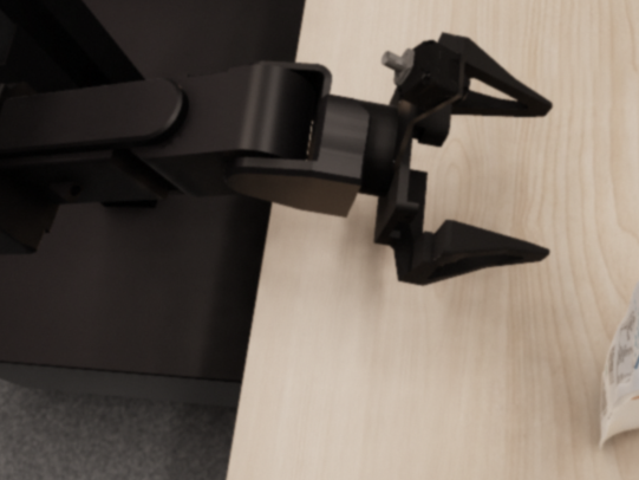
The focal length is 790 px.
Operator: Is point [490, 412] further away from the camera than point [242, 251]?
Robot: No
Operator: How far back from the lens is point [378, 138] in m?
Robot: 0.459
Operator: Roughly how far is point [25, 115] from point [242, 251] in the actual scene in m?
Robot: 0.534
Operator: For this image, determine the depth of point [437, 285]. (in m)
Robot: 0.557
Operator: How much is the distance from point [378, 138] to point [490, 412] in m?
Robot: 0.197
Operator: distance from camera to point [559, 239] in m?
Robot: 0.548
